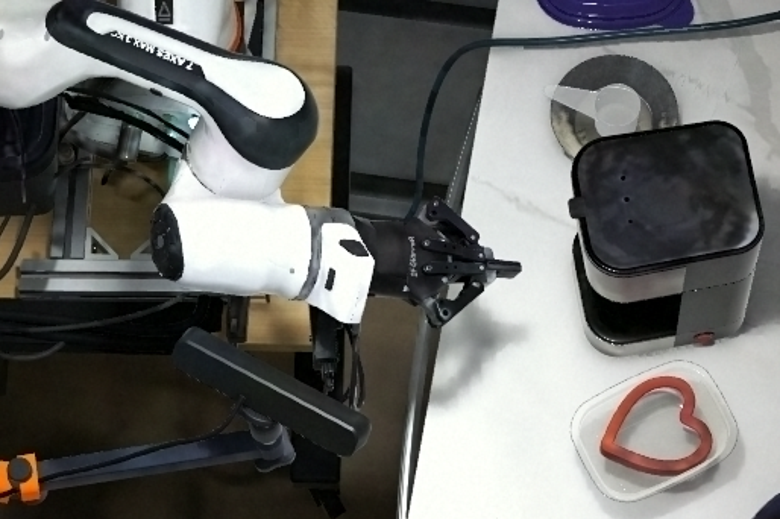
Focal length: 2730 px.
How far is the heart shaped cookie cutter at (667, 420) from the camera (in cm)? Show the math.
Real span ≈ 10.2 cm
Endpoints: (641, 473), (687, 382)
Span in the image = √((687 - 641)² + (473 - 382)²) = 102 px
Depth = focal length × real span / span in the image = 2730 × 10.2 / 102 = 273.0 cm
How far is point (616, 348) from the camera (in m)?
2.77
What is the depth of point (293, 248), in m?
2.48
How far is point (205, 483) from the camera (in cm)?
375.1
